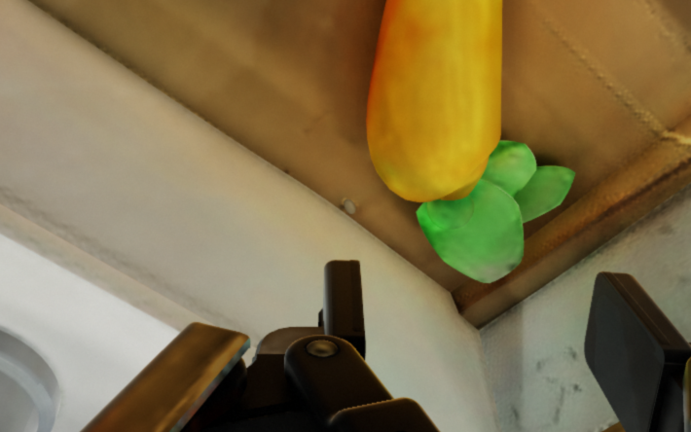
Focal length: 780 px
In camera coordinates, the yellow toy vegetable at (448, 131) has a depth of 8.9 in.
Point (590, 141) appears at a camera distance of 10.8 in.
Of point (471, 38) and point (685, 215), nearest the camera position is point (471, 38).
Point (538, 328) sits 11.4 in from the camera.
The vector from point (685, 215) to the yellow toy vegetable at (448, 131) has a length of 3.8 in.
Between point (442, 298) and point (528, 23), the lens is nearest to point (528, 23).
